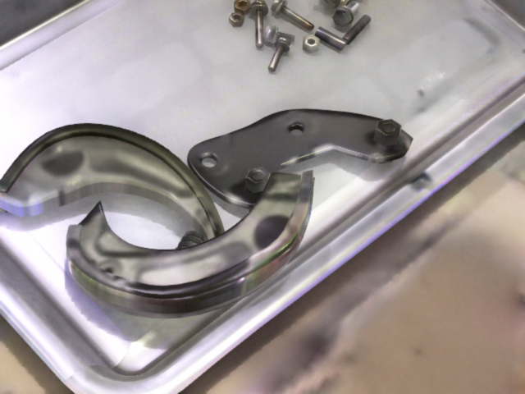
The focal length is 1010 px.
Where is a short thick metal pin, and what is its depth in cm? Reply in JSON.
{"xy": [330, 39], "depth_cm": 48.9}
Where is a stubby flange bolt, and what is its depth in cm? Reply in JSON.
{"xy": [341, 20], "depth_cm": 49.4}
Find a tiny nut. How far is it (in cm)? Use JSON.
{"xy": [307, 45], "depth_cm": 48.7}
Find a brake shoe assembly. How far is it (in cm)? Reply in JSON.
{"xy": [255, 251], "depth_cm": 38.4}
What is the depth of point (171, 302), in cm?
38.0
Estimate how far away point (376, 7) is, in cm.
50.9
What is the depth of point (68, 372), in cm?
37.5
